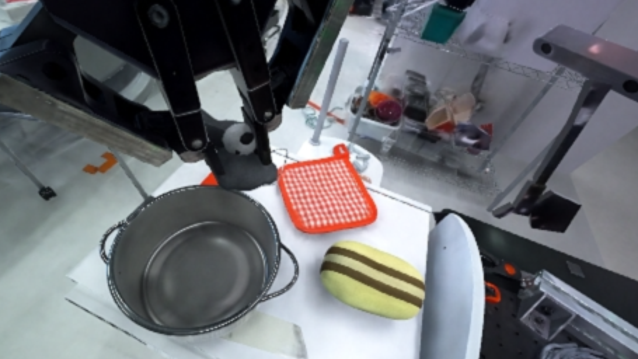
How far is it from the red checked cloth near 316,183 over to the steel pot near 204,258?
15.6 cm
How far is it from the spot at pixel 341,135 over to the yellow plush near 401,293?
164.4 cm
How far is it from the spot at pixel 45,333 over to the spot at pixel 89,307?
99.4 cm
